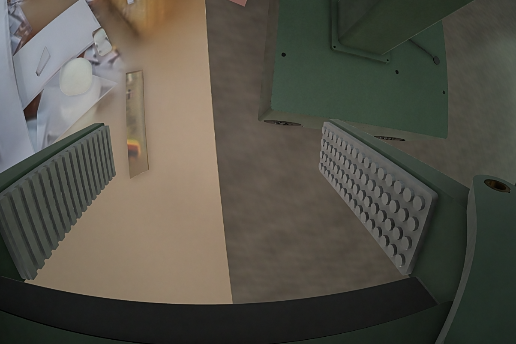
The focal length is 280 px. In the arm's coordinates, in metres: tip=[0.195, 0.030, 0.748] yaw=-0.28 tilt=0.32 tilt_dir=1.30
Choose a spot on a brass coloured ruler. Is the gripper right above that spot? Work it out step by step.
Brass coloured ruler: at (135, 78)
Where the gripper would land: (224, 148)
Error right in the picture ≈ -0.088 m
Error up in the picture ≈ 0.070 m
Picture right, in the arm's axes = (cos(yaw), sin(yaw)) = (cos(-0.28), sin(-0.28)) = (0.961, -0.276)
Picture up, in the arm's axes = (-sin(yaw), cos(yaw)) = (0.276, 0.961)
Move = error right × picture right + error up × picture up = -0.088 × (0.961, -0.276) + 0.070 × (0.276, 0.961) = (-0.065, 0.092) m
New position = tip + move = (0.195, 0.030) + (-0.065, 0.092) = (0.130, 0.122) m
Distance to move = √((-0.065)² + 0.092²) = 0.113 m
Lined up (within 0.02 m)? 0.113 ≥ 0.02, so no
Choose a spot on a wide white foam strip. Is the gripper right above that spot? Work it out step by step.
Wide white foam strip: at (66, 39)
Where the gripper would land: (224, 148)
Error right in the picture ≈ -0.180 m
Error up in the picture ≈ 0.126 m
Picture right, in the arm's axes = (cos(yaw), sin(yaw)) = (cos(-0.28), sin(-0.28)) = (0.961, -0.276)
Picture up, in the arm's axes = (-sin(yaw), cos(yaw)) = (0.276, 0.961)
Move = error right × picture right + error up × picture up = -0.180 × (0.961, -0.276) + 0.126 × (0.276, 0.961) = (-0.138, 0.171) m
New position = tip + move = (0.195, 0.030) + (-0.138, 0.171) = (0.057, 0.201) m
Distance to move = √((-0.138)² + 0.171²) = 0.220 m
Lined up (within 0.02 m)? 0.220 ≥ 0.02, so no
